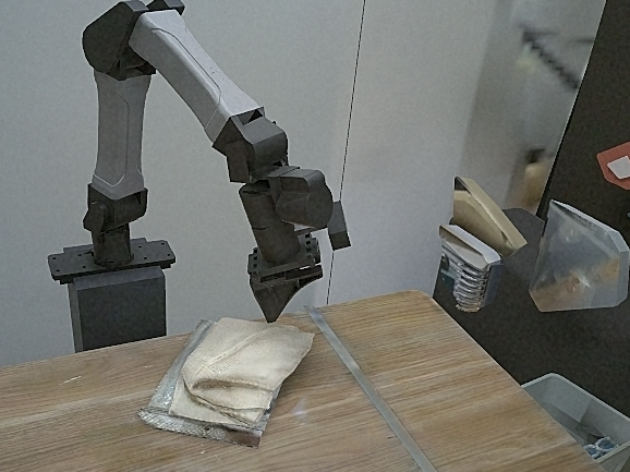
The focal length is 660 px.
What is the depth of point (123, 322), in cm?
112.3
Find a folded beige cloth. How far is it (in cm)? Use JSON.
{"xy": [232, 363], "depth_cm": 86.9}
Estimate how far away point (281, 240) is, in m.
0.89
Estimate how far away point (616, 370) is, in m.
1.92
